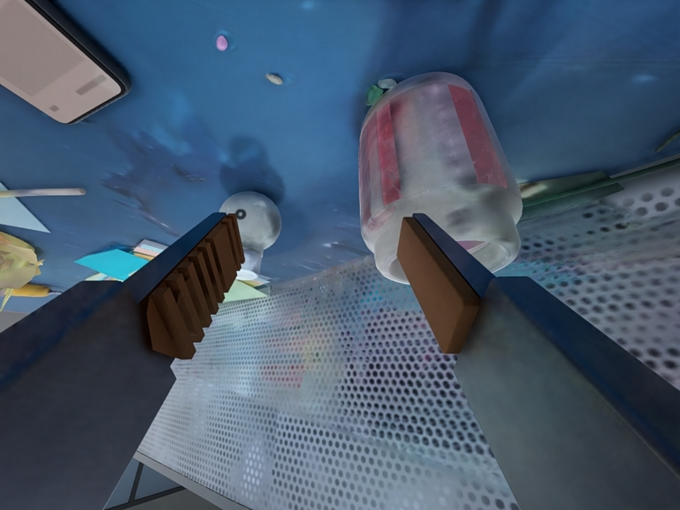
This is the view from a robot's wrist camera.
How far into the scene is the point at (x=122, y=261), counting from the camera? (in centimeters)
40.0 cm
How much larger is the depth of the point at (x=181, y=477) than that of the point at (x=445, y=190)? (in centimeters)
38.7 cm
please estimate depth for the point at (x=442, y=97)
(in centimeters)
13.7 cm
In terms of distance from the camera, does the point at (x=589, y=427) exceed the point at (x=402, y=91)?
no
